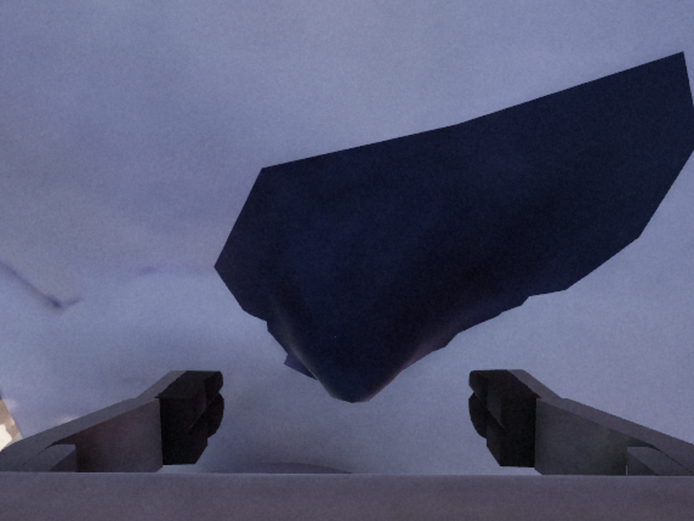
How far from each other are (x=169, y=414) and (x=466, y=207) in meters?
0.12

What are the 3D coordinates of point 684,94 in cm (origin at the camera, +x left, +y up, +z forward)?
(-12.7, 6.3, 10.7)

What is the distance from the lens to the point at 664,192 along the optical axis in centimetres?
12.3

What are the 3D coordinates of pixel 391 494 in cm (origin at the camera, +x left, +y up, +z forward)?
(-0.5, -2.8, 3.5)

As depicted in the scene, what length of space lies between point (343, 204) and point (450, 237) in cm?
4.8

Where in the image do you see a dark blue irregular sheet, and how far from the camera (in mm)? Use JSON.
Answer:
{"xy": [386, 260], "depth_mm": 118}

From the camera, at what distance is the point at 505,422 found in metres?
0.07

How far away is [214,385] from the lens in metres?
0.08

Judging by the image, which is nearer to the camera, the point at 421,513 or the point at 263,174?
the point at 421,513

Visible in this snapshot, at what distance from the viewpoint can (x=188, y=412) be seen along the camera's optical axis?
0.07 meters

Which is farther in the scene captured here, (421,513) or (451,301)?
(451,301)

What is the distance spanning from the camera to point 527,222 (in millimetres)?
125

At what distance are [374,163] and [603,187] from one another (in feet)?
0.33

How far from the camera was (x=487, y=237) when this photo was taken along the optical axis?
0.12 metres

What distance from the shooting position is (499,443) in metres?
0.07

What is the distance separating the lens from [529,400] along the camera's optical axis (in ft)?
0.23

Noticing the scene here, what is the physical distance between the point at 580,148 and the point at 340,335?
0.12 metres
